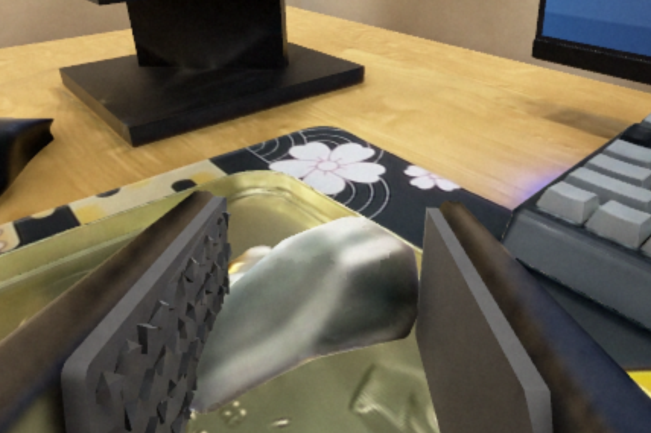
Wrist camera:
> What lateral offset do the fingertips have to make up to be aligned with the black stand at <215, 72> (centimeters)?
left: 11.5
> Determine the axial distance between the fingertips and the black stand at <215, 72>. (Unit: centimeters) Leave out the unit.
39.5
